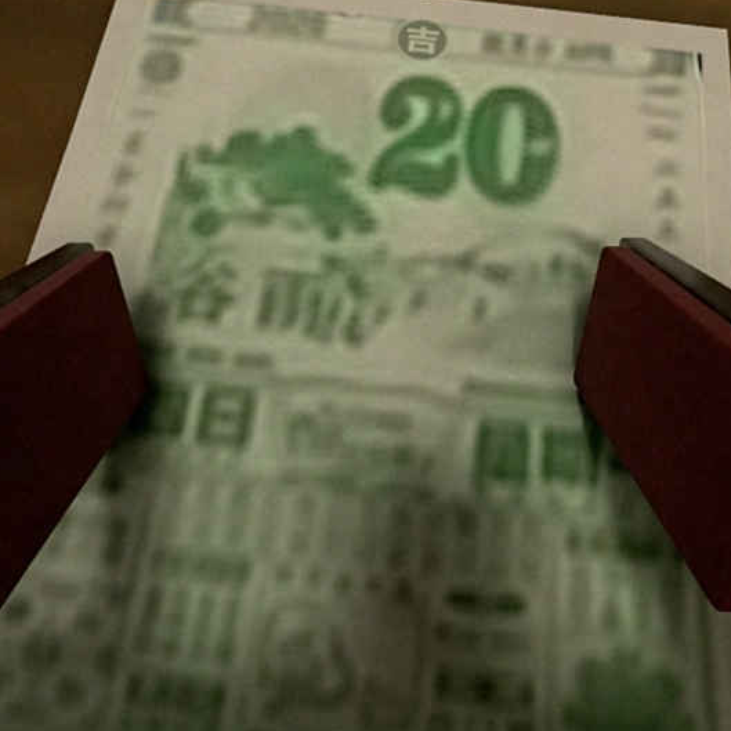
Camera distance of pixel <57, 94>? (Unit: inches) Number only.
4.0
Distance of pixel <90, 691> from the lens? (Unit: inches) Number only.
2.9
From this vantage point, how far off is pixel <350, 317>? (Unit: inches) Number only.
3.4
